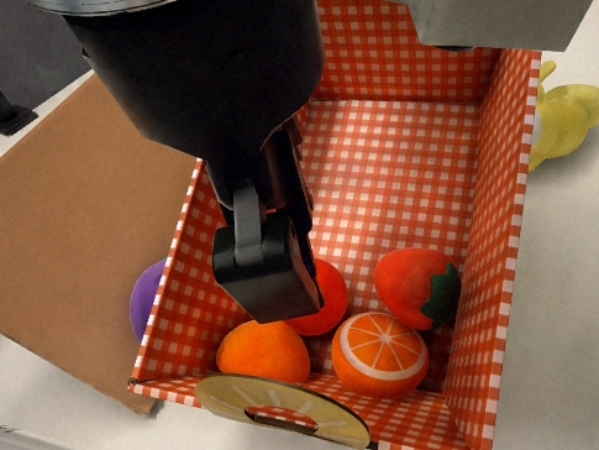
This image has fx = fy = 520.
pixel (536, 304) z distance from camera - 34.2 cm
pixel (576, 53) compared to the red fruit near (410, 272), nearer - the red fruit near (410, 272)
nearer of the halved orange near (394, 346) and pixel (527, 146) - pixel (527, 146)
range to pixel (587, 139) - 43.2 cm
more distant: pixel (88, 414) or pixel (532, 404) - pixel (88, 414)
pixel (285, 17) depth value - 14.9 cm
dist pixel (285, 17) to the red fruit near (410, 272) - 17.7 cm
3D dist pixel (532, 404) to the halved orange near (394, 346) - 9.6 cm
